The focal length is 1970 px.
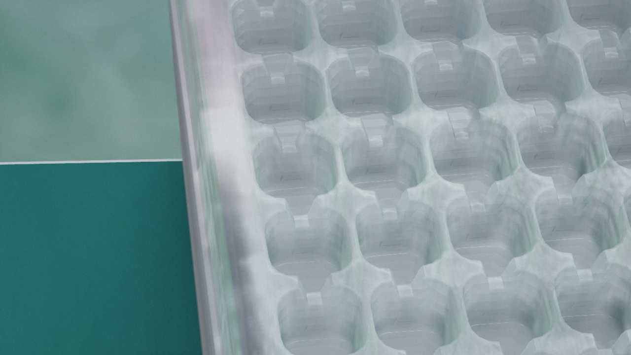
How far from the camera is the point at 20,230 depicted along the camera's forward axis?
845 millimetres

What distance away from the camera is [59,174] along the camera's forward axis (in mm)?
861

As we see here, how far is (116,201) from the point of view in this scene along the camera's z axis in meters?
0.852

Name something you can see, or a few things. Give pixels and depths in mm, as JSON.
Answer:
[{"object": "empty blister tray", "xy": [221, 191], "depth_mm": 648}]

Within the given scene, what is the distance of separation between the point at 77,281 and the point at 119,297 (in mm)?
20

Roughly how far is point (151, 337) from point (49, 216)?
0.077 m

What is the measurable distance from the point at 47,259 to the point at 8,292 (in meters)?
0.022

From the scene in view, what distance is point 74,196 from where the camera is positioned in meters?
0.854

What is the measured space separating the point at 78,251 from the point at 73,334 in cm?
4.1

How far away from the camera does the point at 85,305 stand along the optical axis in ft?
2.701

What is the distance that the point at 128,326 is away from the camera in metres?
0.817

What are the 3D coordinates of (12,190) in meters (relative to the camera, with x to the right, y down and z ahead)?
(-0.132, 0.006, 0.857)

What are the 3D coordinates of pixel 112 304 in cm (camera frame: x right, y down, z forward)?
(-8.5, 5.3, 82.3)

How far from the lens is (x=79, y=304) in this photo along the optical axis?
0.823 m

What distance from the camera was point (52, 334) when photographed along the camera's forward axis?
81.6cm
